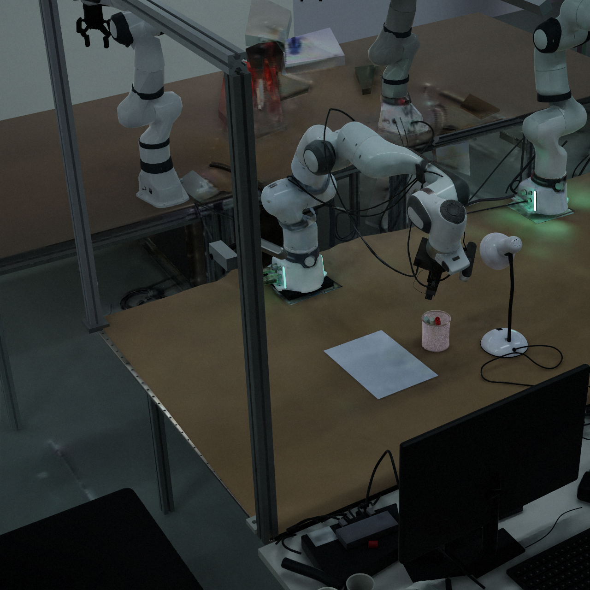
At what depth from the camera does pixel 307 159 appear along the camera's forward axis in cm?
337.9

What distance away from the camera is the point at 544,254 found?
4.024m

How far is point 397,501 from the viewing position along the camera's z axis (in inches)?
117.43

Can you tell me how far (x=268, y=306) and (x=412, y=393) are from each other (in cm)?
65.5

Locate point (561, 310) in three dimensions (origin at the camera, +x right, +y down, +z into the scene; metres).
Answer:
(0.843, 0.049, 3.714)

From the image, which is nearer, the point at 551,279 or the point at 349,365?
the point at 349,365

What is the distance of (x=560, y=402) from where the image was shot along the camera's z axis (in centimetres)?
269.0

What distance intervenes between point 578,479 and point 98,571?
1283mm

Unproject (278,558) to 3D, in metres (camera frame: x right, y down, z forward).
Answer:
(-0.039, 0.634, 2.824)

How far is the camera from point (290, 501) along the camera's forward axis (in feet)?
9.796

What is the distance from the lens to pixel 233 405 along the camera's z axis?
131.65 inches

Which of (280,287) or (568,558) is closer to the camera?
(568,558)

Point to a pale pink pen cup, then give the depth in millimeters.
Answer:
(444, 344), 3533 millimeters

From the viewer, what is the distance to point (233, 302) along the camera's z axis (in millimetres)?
3829

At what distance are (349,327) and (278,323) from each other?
22.7cm

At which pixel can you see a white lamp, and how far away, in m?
[500,341], 3.512 m

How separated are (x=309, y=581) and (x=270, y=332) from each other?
107.3 centimetres

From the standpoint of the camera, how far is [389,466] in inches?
121.65

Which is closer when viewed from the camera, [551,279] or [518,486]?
[518,486]
